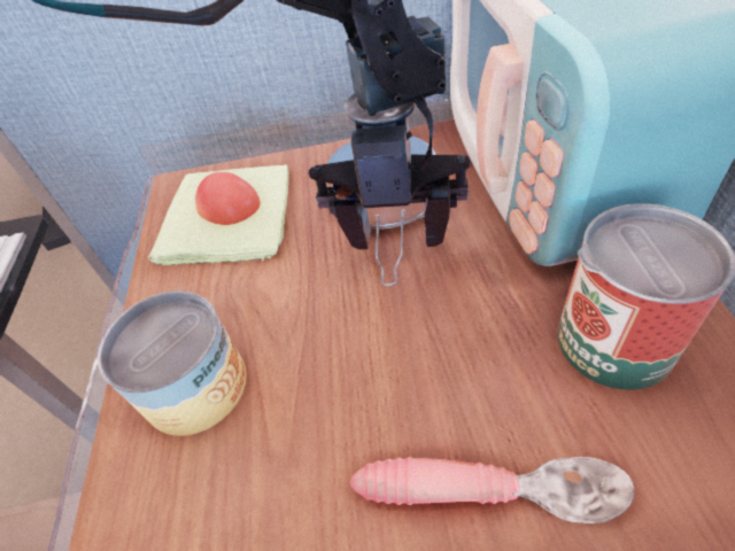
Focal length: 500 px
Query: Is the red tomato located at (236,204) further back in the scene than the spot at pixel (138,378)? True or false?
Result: True.
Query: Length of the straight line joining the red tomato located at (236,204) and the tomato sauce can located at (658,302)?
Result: 30.0 cm.
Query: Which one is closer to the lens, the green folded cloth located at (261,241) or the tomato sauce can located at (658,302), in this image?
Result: The tomato sauce can.
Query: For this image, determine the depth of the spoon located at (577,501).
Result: 24.5 cm.
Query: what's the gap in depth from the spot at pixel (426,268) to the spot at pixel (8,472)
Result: 71.3 cm.
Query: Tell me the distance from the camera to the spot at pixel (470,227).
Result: 37.9 cm.
